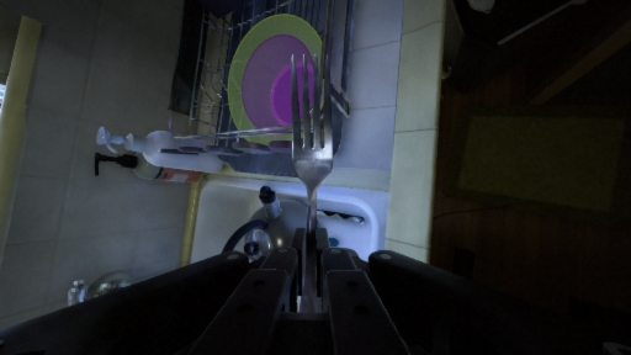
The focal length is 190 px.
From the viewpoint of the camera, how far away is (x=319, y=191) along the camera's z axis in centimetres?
35.4

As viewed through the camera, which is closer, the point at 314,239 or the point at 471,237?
the point at 314,239

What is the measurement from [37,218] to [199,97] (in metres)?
0.38

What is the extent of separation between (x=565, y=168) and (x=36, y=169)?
1.64 metres

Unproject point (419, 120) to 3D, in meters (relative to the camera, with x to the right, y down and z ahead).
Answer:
(0.148, -0.081, 0.265)

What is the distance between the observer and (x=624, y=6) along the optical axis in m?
0.50

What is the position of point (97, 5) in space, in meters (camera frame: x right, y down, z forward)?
(-0.403, -0.319, 0.345)

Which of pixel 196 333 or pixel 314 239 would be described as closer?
pixel 196 333

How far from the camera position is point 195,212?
1.669 feet

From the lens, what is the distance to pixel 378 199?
30.6 cm

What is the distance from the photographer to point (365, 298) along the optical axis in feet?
0.14

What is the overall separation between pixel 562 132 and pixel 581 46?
39.0cm

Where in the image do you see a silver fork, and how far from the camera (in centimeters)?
[317, 163], 12.7 centimeters

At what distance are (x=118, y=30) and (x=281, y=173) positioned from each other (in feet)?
1.43

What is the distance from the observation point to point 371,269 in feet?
0.23

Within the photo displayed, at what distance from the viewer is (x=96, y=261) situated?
36.5 centimetres

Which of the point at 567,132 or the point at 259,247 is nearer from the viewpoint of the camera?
the point at 259,247

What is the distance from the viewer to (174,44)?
455 millimetres

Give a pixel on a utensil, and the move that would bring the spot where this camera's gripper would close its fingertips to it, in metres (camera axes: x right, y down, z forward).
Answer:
(344,218), offset (0.077, 0.062, 0.353)
